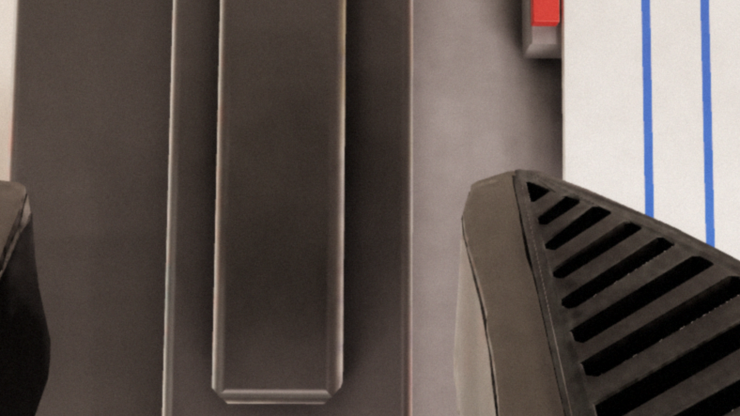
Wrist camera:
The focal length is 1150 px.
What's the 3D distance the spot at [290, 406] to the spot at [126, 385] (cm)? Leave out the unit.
5.8

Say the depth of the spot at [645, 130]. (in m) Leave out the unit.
0.191

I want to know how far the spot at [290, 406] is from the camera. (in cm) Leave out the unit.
16.4

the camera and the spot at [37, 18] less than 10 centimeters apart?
no

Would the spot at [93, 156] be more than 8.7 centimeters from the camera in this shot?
yes

